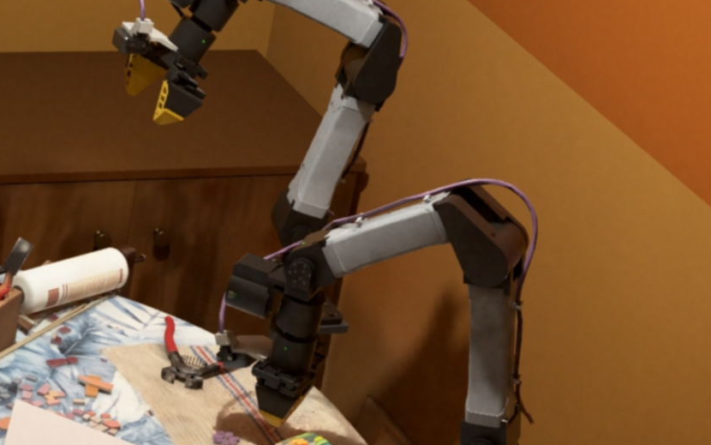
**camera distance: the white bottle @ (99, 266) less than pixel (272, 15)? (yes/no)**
yes

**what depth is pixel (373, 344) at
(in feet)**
15.5 feet.

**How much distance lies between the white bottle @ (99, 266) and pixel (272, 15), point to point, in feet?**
About 4.4 feet.

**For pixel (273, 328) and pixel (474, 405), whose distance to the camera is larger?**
I'd go with pixel (273, 328).

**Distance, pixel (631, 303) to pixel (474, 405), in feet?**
The distance is about 2.2 feet.

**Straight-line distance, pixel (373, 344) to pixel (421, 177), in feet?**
Around 1.2 feet.

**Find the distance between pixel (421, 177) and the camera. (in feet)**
The depth is 14.9 feet.

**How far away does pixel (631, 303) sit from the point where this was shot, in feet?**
Roughly 13.1 feet.

